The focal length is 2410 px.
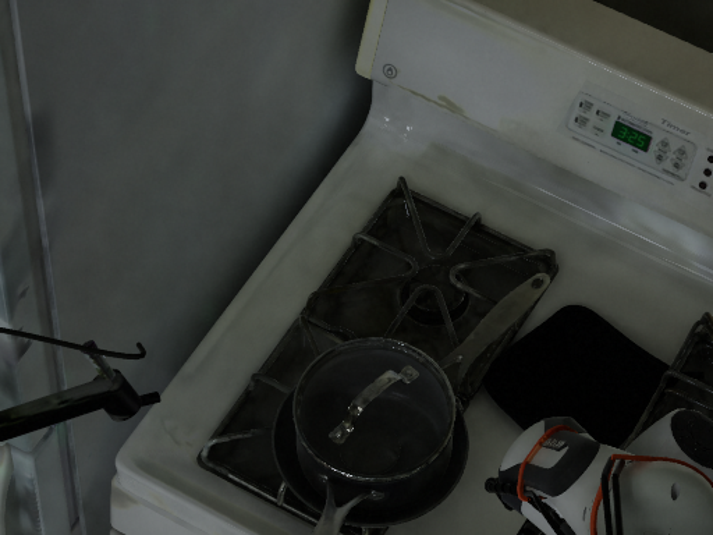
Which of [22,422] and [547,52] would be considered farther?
[547,52]

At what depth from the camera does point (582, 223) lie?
2803mm

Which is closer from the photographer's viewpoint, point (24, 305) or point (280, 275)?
point (24, 305)

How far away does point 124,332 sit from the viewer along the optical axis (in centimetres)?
255.2

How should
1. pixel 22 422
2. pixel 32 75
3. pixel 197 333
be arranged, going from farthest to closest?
pixel 197 333 → pixel 22 422 → pixel 32 75

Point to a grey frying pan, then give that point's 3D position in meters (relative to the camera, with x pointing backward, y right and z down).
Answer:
(492, 321), at (-2.601, 0.147, 0.058)

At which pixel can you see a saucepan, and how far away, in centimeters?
(398, 489), 247.1 centimeters

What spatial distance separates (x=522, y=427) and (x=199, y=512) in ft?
1.204

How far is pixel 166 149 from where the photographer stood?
2429mm

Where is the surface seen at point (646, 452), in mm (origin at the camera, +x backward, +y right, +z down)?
(-2246, 271, 172)

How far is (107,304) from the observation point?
2473 millimetres

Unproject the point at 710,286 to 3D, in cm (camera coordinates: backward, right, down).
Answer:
(-275.8, 40.6, 2.2)

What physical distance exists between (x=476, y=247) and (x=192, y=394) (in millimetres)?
391

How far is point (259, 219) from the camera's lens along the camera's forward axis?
9.134ft

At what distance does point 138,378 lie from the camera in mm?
2654

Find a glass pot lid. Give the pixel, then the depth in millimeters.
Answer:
(351, 385), 2499 millimeters

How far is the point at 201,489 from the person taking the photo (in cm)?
258.3

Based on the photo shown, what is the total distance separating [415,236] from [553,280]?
17.4 cm

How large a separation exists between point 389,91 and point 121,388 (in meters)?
0.700

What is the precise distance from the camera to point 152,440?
8.584 ft

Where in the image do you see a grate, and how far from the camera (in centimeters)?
(355, 286), 270.6 centimeters
